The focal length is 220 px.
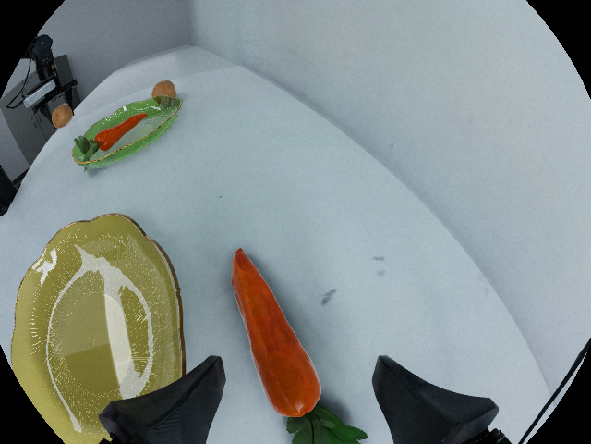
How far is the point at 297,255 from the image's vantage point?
205 millimetres

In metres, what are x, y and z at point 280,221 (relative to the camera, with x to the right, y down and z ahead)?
(-0.016, 0.000, 0.228)

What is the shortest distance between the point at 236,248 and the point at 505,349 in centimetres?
32.4

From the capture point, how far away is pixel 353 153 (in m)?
0.32

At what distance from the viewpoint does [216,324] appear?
159 millimetres

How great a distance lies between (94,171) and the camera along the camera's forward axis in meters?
0.27

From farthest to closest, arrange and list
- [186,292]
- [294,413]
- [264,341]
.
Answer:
[186,292] → [264,341] → [294,413]

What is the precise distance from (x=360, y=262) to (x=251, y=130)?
0.890ft

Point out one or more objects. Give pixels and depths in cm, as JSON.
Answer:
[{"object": "brown potato", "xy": [68, 117], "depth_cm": 29.5}]

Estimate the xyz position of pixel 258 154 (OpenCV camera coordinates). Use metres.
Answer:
(-0.053, -0.096, 0.300)

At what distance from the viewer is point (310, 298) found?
0.589 feet

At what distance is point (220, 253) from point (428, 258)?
0.22 metres

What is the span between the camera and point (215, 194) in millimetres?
246

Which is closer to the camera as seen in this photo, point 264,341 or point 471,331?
point 264,341

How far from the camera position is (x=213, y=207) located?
23.4 cm

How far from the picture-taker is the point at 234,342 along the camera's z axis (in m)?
0.15

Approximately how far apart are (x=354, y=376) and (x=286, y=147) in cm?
29.5

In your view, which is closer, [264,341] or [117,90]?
[264,341]
